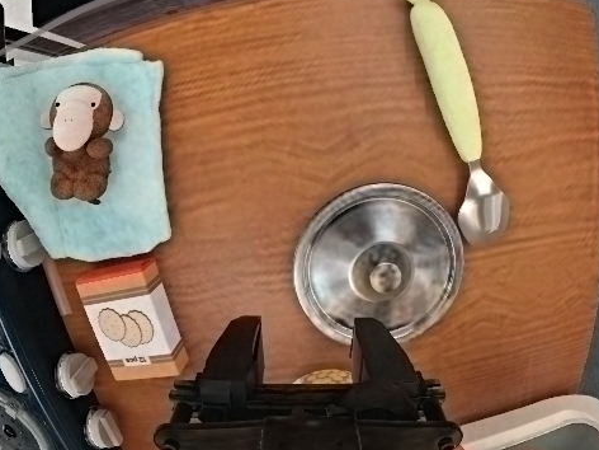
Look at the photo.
Q: left or right of the jaws: the silver pot lid @ x=385, y=267
A: Right
Q: Where does the surface at x=534, y=115 sit laterally compared with the fingertips?
A: Right by 136 mm
Q: how to center the jaws on the stove knob @ x=78, y=368? left or right, up or down, how much
A: Left by 153 mm / down by 50 mm
Q: In 3D, how far are the fingertips from the spoon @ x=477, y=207?
A: 114 mm
Q: How far left/right must the TCP travel to sit in line with the surface at x=322, y=26?
A: Right by 8 mm
Q: If the gripper were to line up with the surface at x=363, y=12, would it shift left or right?
A: Right
Q: how far do I still have to push forward to be even with the silver pot lid @ x=385, y=267
A: 37 mm
Q: Still short of the stove knob @ x=78, y=368 after the jaws advance 50 mm straight ahead?
A: No
